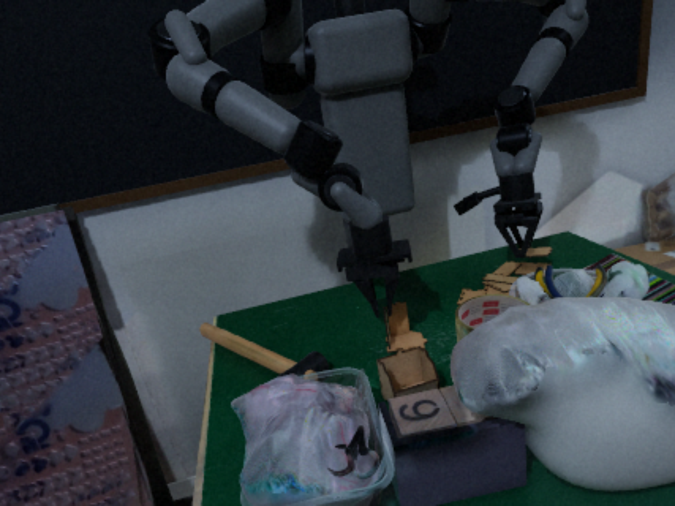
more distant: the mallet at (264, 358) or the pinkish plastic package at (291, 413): The mallet
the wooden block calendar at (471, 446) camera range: 41.7 centimeters
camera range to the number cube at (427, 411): 44.0 centimeters
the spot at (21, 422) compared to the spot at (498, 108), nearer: The spot at (498, 108)
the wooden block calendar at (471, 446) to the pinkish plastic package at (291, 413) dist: 16.9 centimeters
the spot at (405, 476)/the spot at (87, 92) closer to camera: The spot at (405, 476)
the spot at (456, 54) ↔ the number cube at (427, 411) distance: 110.6 centimeters
